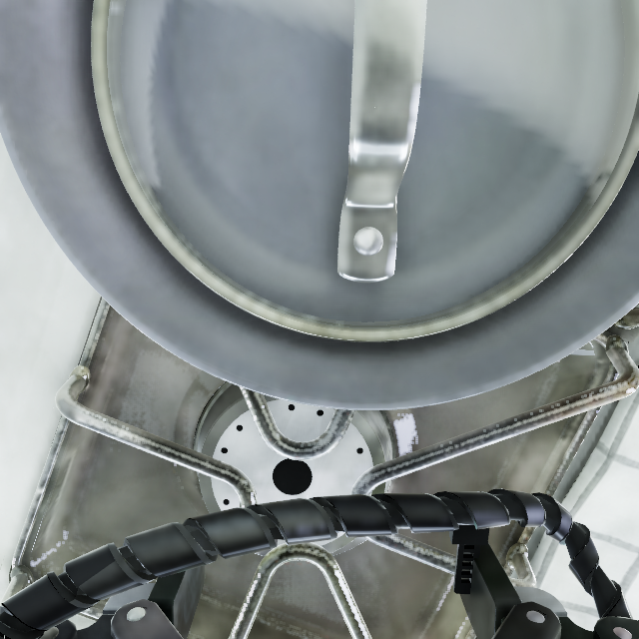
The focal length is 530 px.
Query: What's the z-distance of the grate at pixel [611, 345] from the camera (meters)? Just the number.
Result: 0.224
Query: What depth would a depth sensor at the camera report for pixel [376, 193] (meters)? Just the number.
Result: 0.146
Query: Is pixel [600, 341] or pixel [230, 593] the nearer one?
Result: pixel [600, 341]
